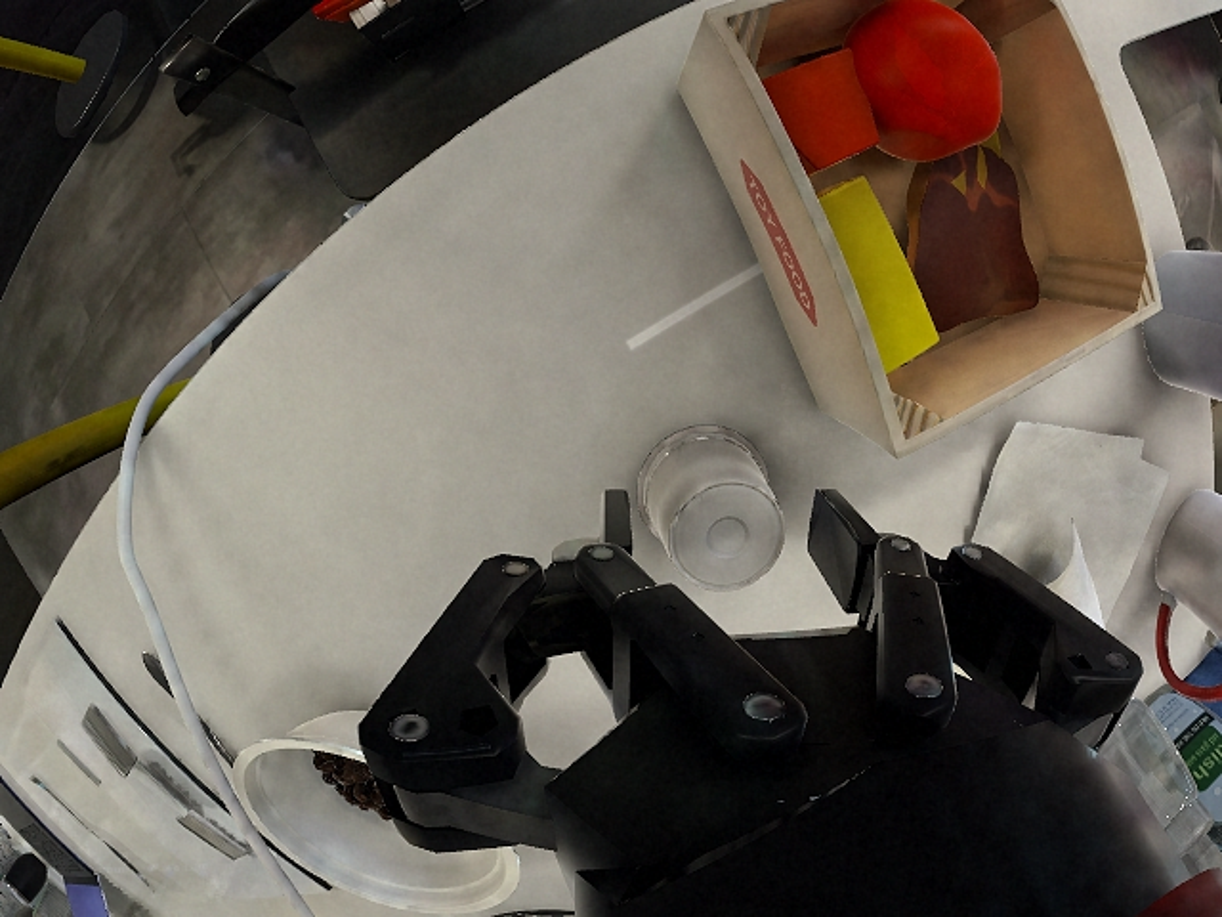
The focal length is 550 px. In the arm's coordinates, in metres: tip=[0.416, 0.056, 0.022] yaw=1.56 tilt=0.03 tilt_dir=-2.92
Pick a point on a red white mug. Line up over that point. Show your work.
Red white mug: pixel (1188, 537)
Going straight down, the gripper lands at: (697, 470)
Offset right in the picture ≈ 0.310 m
Offset up in the picture ≈ -0.036 m
Picture right, in the arm's axes = (cos(yaw), sin(yaw)) = (cos(1.56), sin(1.56)) = (0.011, 1.000)
Picture up, in the arm's axes = (-sin(yaw), cos(yaw)) = (-1.000, 0.011)
Move = offset right × picture right + offset up × picture up = 0.310 × (0.011, 1.000) + (-0.036) × (-1.000, 0.011) = (0.039, 0.310) m
New position = tip + move = (0.416, 0.056) + (0.039, 0.310) = (0.455, 0.366) m
Length of the move = √(0.039² + 0.310²) = 0.312 m
Already lined up (within 0.02 m)? 0.312 ≥ 0.02, so no
